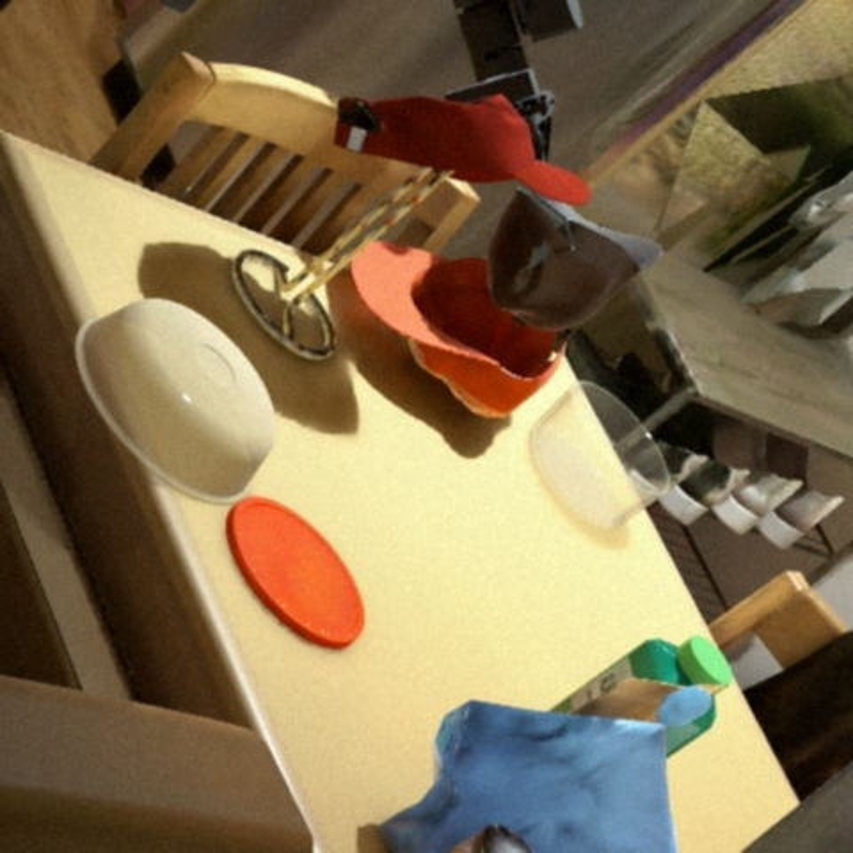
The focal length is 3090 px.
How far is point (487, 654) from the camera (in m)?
2.890
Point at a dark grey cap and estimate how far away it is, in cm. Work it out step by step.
Location: (578, 278)
Opposite edges: (490, 241), (614, 295)
Span in the image = √((614 − 490)² + (295 − 241)²) = 135 px
Real span ≈ 14.4 cm
Depth = focal length × real span / span in the image = 3090 × 14.4 / 135 = 329.6 cm
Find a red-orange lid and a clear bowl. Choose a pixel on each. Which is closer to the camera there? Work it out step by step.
Red-orange lid: pixel (326, 585), depth ≈ 271.0 cm
Clear bowl: pixel (610, 464), depth ≈ 322.3 cm
Depths: 271.0 < 322.3
Answer: red-orange lid
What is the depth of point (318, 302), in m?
3.074
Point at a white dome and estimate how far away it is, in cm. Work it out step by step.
Location: (148, 398)
Opposite edges: (100, 316), (255, 471)
Span in the image = √((255 − 100)² + (471 − 316)²) = 219 px
Real span ≈ 18.9 cm
Depth = focal length × real span / span in the image = 3090 × 18.9 / 219 = 266.7 cm
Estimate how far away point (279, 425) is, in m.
2.857
